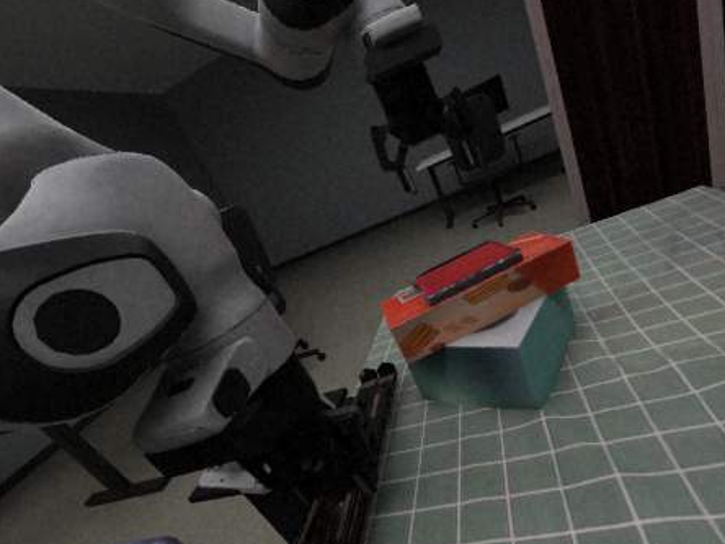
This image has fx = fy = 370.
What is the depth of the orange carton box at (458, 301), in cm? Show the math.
Real span ≈ 22.5 cm
Edges: (393, 334), (572, 245)
Apparent span = √((572 - 393)² + (334 - 245)²) = 200 px
Distance from the camera = focal length × real span / apparent span = 370 × 22.5 / 200 = 41.6 cm
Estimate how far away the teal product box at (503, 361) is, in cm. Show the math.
Real span ≈ 10.3 cm
Edges: (486, 325), (527, 409)
Apparent span = √((527 - 486)² + (409 - 325)²) = 93 px
Distance from the camera = focal length × real span / apparent span = 370 × 10.3 / 93 = 41.0 cm
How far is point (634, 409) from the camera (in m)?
0.362
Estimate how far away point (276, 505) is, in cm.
52.6
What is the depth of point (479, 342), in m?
0.404
